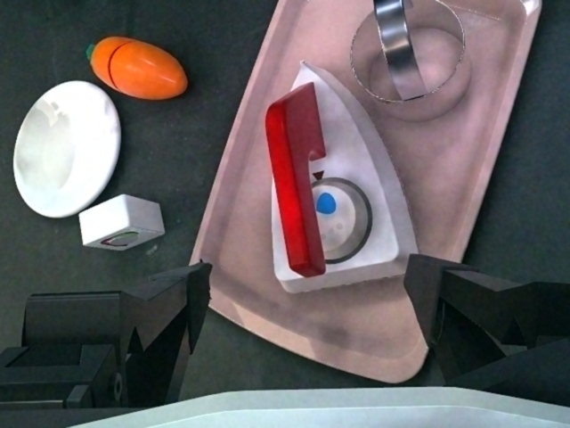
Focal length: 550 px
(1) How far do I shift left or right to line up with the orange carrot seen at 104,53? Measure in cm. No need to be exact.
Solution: Left: 12 centimetres
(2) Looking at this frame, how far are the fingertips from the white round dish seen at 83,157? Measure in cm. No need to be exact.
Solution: 27 centimetres
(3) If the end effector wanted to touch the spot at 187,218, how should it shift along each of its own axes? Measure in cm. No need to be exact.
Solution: Left: 7 centimetres / down: 2 centimetres / forward: 17 centimetres
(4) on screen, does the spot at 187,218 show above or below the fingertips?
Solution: Above
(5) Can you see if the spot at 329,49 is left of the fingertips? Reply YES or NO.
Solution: NO
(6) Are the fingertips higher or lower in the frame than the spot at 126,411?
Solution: Higher
